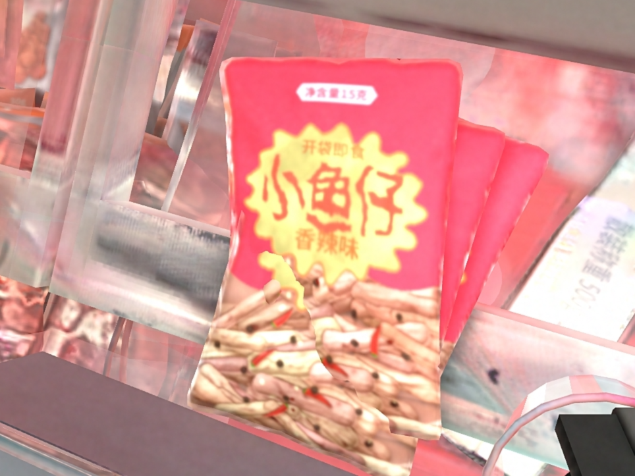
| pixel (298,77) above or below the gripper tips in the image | above |
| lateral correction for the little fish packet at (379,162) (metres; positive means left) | -0.028 |
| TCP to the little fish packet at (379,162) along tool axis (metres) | 0.117 |
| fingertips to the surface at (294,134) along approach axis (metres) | 0.130 |
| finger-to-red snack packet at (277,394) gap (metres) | 0.131 |
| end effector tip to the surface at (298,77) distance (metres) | 0.142 |
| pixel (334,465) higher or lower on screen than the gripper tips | lower |
